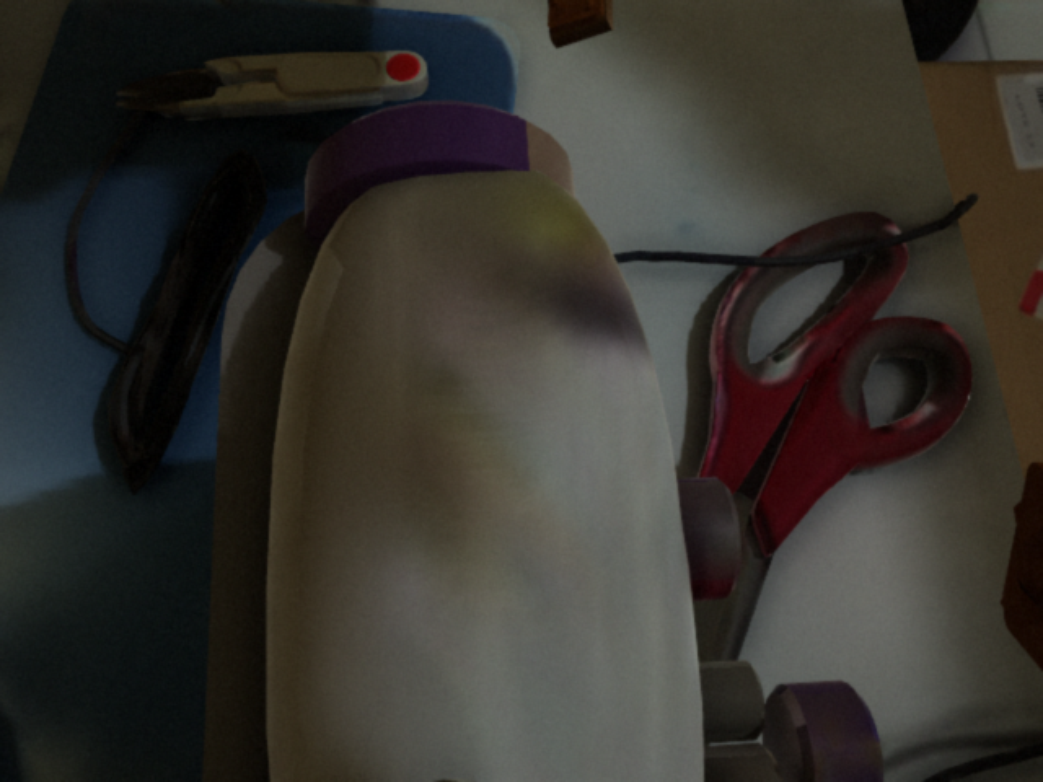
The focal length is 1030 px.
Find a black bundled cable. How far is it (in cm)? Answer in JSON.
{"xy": [134, 390], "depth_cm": 33.3}
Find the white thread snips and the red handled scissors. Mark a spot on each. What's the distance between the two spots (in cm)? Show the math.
White thread snips: pixel (308, 74), depth ≈ 38.2 cm
Red handled scissors: pixel (822, 351), depth ≈ 34.4 cm
Difference in the image plane ≈ 20.7 cm
Depth difference = 38.2 - 34.4 = 3.8 cm
Distance = √(difference in the image plane² + depth difference²) = √(20.7² + 3.8²) = 21.0 cm
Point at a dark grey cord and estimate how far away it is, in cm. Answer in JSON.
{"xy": [897, 238], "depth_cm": 35.3}
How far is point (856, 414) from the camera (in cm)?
33.6
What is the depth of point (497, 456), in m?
0.13
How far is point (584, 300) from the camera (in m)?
0.15
